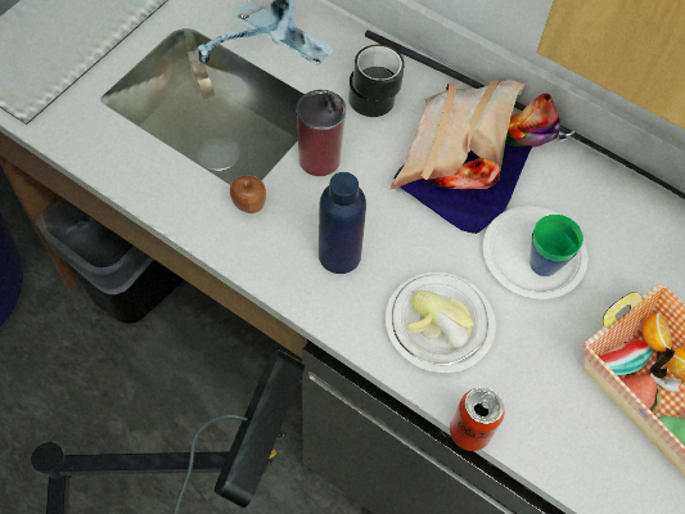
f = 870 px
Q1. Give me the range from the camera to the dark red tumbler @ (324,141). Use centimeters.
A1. approx. 146 centimetres

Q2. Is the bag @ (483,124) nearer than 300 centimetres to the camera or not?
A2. yes

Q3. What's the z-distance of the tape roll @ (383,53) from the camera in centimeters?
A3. approx. 159 centimetres

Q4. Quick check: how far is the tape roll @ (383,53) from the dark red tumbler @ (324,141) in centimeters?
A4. approx. 24 centimetres

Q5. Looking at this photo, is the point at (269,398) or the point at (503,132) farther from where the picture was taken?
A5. the point at (503,132)

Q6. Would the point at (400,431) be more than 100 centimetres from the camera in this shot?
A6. yes

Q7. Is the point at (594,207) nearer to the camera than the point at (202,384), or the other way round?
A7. the point at (594,207)

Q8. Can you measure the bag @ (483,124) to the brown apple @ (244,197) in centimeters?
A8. approx. 45 centimetres

